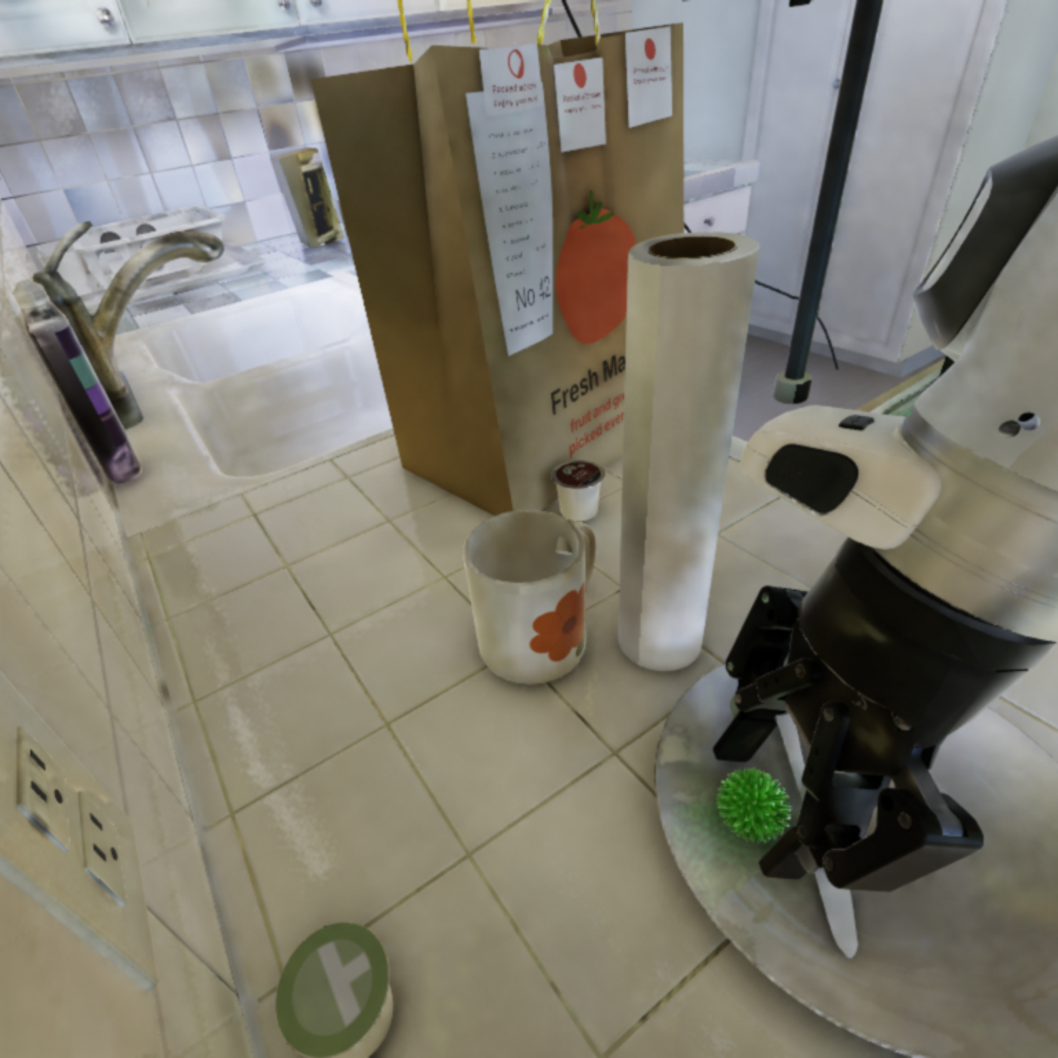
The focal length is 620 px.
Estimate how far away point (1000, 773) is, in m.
0.344
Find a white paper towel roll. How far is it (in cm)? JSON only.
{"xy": [701, 371], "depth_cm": 30.8}
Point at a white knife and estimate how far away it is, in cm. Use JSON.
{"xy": [842, 919], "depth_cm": 30.0}
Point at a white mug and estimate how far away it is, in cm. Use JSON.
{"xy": [511, 612], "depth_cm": 40.5}
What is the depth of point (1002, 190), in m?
0.218
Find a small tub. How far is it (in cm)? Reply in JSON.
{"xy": [329, 976], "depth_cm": 28.3}
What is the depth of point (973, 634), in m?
0.213
